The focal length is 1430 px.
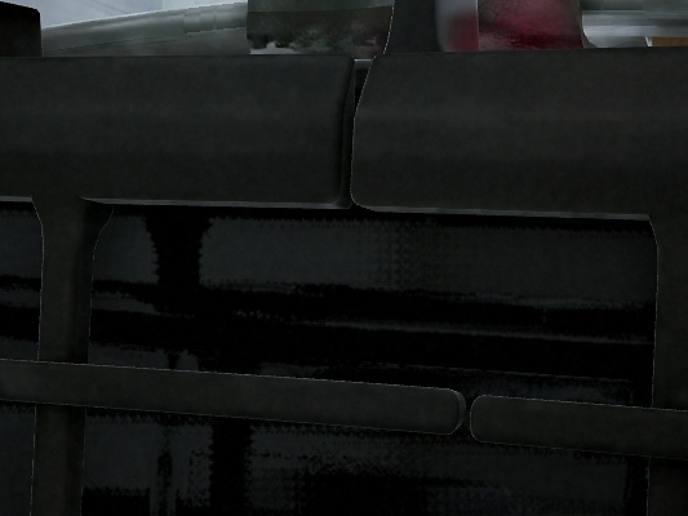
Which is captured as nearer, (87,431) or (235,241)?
(235,241)

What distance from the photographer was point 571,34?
1.508 ft

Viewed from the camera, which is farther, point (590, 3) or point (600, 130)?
point (590, 3)

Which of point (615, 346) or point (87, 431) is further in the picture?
point (87, 431)

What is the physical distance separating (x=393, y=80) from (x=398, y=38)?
0.082 meters

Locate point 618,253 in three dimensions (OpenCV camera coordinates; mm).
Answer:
(64, -1, 334)

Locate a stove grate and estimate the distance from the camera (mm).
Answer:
(115, 118), 337 mm

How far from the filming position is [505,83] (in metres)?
0.309

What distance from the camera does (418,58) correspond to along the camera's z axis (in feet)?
1.051

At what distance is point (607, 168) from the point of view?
29.7cm

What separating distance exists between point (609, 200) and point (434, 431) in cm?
6.2

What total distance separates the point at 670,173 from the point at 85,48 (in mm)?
290

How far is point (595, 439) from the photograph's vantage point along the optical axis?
11.63 inches

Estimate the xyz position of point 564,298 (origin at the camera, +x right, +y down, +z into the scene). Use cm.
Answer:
(5.2, 1.0, 33.8)

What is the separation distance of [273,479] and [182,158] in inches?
3.96

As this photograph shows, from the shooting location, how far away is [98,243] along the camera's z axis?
0.380 metres

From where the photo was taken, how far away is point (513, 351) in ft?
1.140

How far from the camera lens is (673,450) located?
0.951 feet
